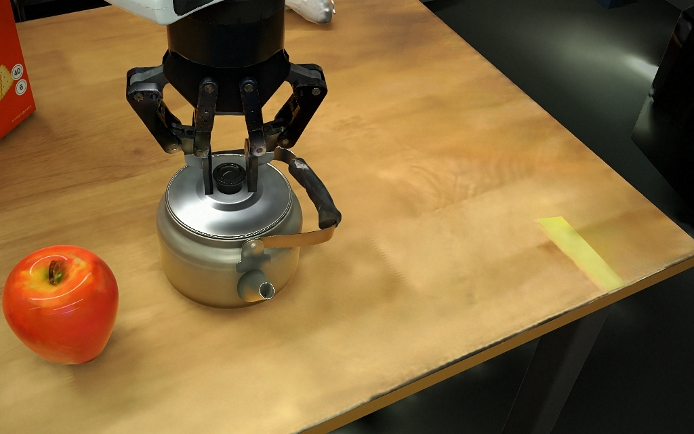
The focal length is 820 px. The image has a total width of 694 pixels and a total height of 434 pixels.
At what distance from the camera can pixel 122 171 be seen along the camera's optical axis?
745mm

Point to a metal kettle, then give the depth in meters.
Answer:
[236,283], 0.613 meters

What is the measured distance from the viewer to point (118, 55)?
0.877m

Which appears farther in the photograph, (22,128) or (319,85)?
(22,128)

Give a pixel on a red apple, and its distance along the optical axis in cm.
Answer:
(79, 295), 53.5 cm

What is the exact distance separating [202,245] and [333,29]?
43.7cm

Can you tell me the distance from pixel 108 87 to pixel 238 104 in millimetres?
329

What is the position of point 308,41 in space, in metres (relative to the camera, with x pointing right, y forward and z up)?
(-0.044, 0.931, 0.200)

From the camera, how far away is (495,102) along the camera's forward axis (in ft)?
2.877

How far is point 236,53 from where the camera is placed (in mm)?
500

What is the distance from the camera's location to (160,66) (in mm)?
544

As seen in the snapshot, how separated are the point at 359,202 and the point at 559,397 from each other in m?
0.355

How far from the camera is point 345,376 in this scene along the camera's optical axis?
0.606m

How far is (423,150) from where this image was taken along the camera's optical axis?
2.648ft

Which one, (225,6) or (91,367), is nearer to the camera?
(225,6)

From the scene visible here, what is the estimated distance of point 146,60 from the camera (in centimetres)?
87.4

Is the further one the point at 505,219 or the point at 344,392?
the point at 505,219

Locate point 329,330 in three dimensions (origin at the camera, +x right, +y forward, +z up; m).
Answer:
(-0.014, 0.635, -0.088)

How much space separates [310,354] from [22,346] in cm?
21.1
